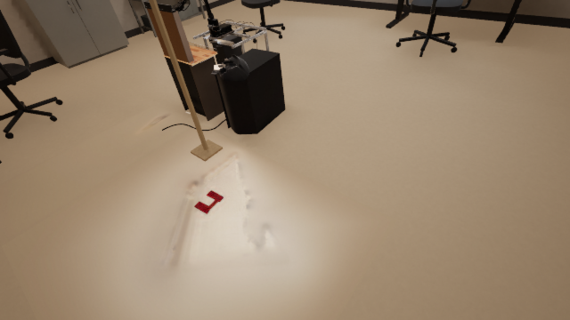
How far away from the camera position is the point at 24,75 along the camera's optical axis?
8.267 ft

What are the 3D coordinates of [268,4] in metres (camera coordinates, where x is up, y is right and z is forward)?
(2.022, -0.213, 3.622)

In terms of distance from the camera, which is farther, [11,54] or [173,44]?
[11,54]

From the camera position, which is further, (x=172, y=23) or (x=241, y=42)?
(x=241, y=42)

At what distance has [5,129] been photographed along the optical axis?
2543 millimetres

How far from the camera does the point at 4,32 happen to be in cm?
237.6

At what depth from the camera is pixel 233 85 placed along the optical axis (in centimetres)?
201.3

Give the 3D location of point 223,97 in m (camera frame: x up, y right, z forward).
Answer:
(0.492, -0.485, 2.194)

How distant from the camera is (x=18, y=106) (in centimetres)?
269.8

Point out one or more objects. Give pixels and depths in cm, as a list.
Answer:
- large black box [263,82]: 213.7 cm

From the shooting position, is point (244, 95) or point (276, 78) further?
point (276, 78)

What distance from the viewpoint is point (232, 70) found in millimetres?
1946

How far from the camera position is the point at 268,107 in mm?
2301

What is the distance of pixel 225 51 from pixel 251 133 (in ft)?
3.060

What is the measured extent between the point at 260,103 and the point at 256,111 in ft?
0.228

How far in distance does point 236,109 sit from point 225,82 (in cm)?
23.1

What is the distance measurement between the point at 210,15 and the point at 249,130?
99.6 centimetres

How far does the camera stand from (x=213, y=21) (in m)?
2.318
